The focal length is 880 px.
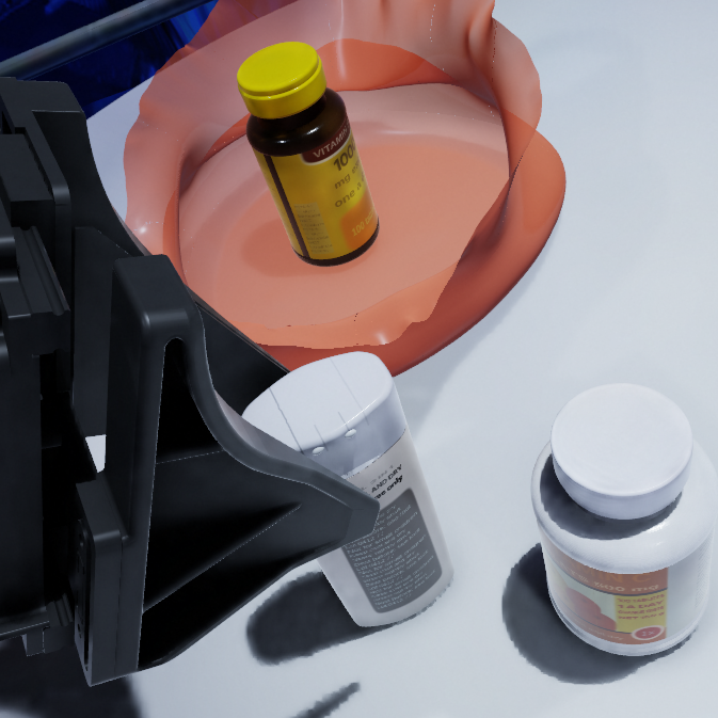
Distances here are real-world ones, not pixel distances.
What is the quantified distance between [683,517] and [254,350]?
0.134 m

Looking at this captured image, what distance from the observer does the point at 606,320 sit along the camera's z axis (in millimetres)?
401

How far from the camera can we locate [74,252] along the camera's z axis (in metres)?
0.221

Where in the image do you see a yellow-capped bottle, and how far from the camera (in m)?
[303,160], 0.412 m

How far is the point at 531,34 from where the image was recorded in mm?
570

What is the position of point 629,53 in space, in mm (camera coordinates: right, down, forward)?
(164, -185, 530)

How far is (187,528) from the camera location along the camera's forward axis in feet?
0.670

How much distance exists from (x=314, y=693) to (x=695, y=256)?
0.261 m

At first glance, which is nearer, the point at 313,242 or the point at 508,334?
the point at 508,334

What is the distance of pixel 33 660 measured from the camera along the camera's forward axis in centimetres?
36.0

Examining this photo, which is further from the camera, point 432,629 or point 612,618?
point 432,629

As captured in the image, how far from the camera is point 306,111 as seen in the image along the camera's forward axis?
0.405 m

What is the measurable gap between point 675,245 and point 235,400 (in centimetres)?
25.0

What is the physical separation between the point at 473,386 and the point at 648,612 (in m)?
0.144

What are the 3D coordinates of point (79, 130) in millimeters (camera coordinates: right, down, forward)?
(-64, -53, 203)

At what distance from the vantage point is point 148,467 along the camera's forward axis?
0.161 meters

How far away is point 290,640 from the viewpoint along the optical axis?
13.29 inches
